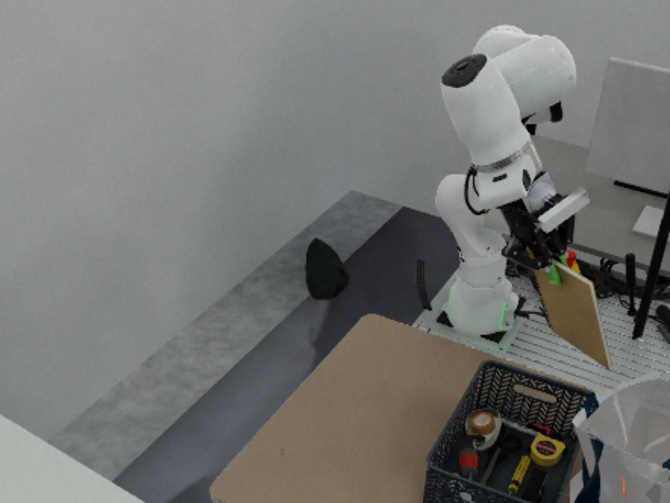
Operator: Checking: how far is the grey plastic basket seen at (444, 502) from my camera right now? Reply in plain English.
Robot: From the viewpoint of this photo, the grey plastic basket seen at (444, 502) is 136 cm away.
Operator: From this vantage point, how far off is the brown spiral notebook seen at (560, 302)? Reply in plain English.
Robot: The brown spiral notebook seen at (560, 302) is at a depth of 126 cm.
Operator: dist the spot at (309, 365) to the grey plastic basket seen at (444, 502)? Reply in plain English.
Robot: The segment joining the spot at (309, 365) and the grey plastic basket seen at (444, 502) has a length of 166 cm.
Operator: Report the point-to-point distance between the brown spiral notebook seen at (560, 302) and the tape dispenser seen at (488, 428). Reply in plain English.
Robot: Taking depth into account, the brown spiral notebook seen at (560, 302) and the tape dispenser seen at (488, 428) are 34 cm apart.
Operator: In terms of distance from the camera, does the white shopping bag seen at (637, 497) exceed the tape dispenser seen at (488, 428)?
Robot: no
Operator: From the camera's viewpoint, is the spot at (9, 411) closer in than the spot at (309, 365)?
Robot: yes
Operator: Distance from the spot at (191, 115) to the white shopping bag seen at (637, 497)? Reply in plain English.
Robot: Straight-line distance, the white shopping bag seen at (637, 497) to the spot at (191, 115): 216 cm.
